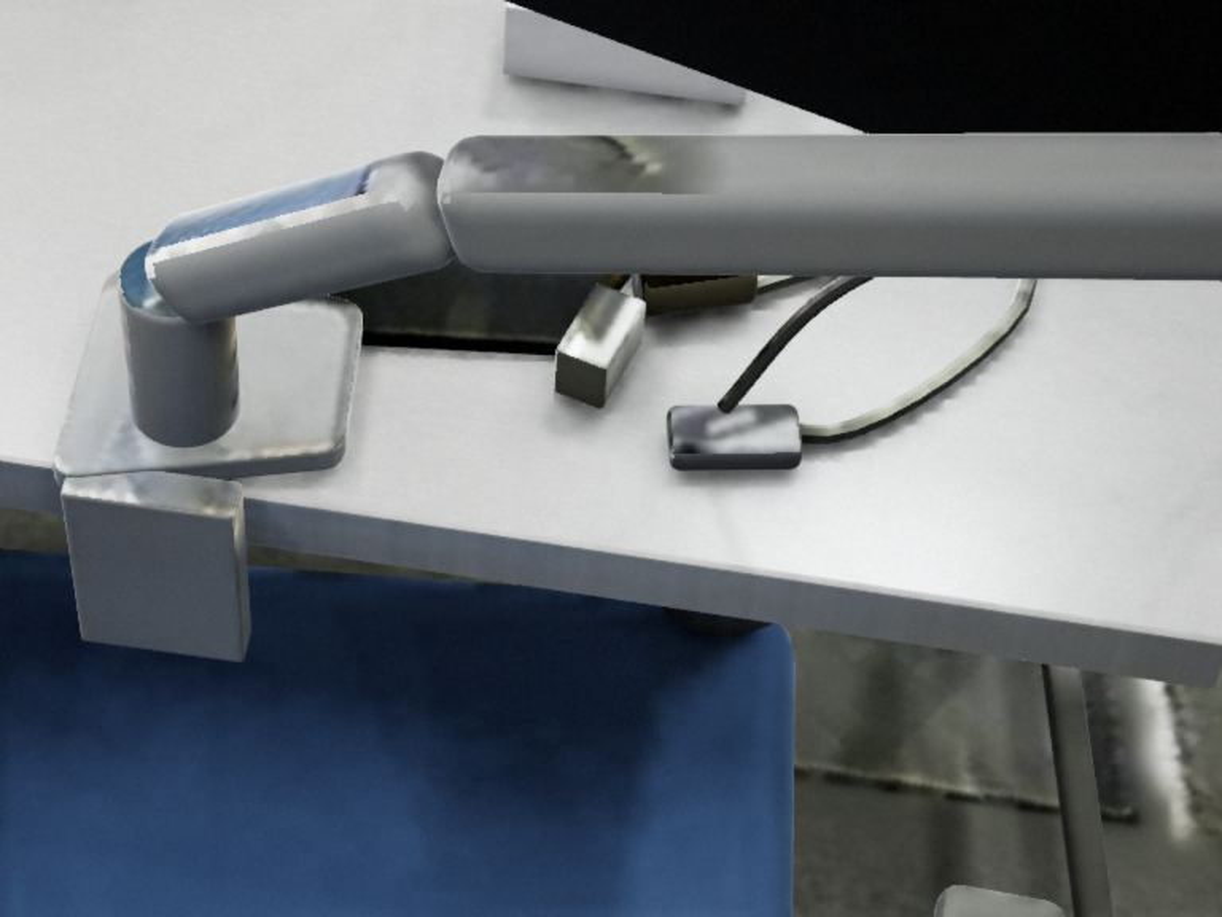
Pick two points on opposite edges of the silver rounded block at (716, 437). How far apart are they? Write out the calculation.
Real size ≈ 4.7 cm
Edges: (667, 437), (800, 437)
Apparent size = 800 - 667 = 133 px
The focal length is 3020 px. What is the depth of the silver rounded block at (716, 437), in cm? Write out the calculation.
Distance from the camera = focal length · real size / apparent size = 3020 · 4.7 / 133 = 106.7 cm
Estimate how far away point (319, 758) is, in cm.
131.8
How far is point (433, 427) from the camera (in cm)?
106.4
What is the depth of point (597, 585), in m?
1.05
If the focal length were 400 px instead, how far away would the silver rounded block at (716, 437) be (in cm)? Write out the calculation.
Distance from the camera = focal length · real size / apparent size = 400 · 4.7 / 133 = 14.1 cm
